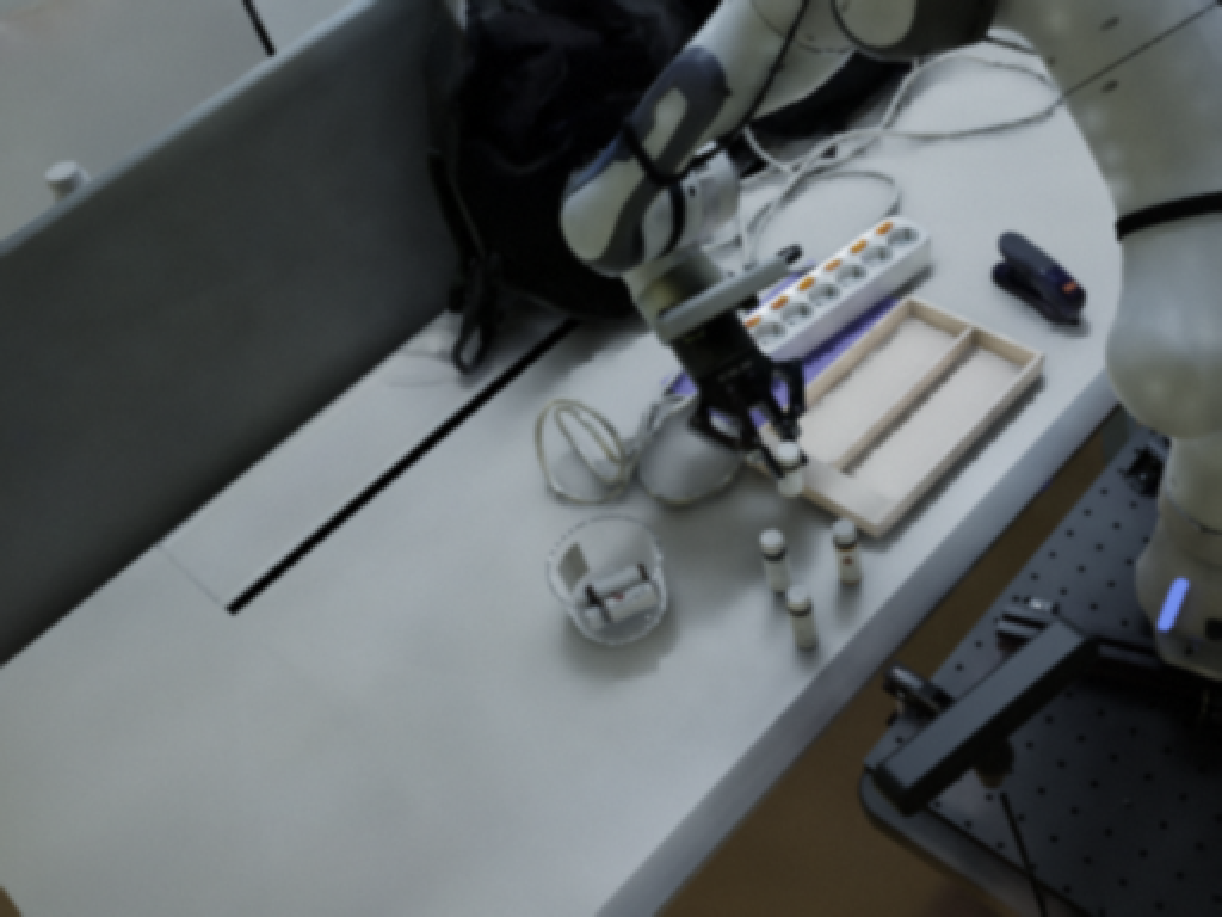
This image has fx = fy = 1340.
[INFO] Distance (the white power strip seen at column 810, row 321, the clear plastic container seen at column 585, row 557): 0.39 meters
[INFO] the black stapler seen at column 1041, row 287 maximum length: 0.11 meters
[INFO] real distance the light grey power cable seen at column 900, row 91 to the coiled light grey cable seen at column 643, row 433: 0.67 meters
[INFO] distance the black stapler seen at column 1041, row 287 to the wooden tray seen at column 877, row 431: 0.25 meters
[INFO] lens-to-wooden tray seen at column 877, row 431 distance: 1.43 meters
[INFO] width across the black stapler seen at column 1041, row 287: 0.06 meters
